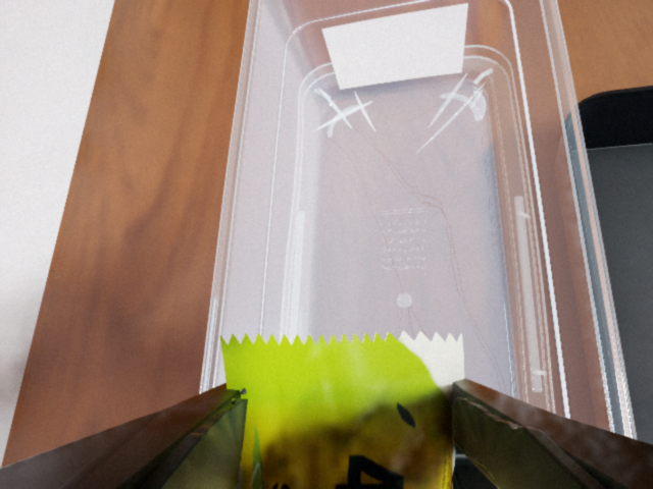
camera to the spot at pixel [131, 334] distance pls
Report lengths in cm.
28.0 cm.

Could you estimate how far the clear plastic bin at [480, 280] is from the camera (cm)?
22.6 cm.

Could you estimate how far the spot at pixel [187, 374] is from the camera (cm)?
26.0 cm.

